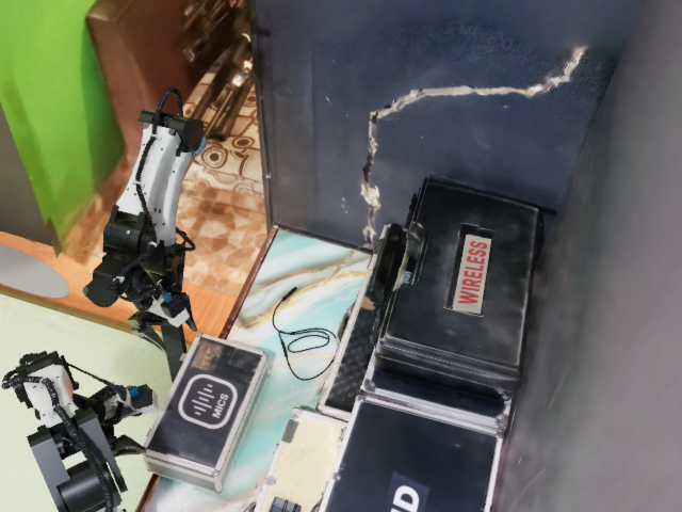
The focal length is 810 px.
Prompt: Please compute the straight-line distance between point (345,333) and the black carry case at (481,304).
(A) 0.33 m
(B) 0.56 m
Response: (A) 0.33 m

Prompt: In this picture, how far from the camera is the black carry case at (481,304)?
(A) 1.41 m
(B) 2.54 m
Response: (A) 1.41 m

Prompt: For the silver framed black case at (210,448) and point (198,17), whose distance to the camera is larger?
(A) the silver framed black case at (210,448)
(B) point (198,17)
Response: (B) point (198,17)

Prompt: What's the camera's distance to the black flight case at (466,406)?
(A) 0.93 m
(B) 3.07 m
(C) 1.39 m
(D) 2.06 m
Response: (C) 1.39 m

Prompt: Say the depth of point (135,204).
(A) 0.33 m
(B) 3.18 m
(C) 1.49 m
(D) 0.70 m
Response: (C) 1.49 m

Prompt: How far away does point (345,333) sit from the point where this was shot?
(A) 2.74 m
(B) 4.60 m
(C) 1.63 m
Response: (C) 1.63 m

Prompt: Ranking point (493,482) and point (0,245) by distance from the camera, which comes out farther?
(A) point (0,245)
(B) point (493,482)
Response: (A) point (0,245)

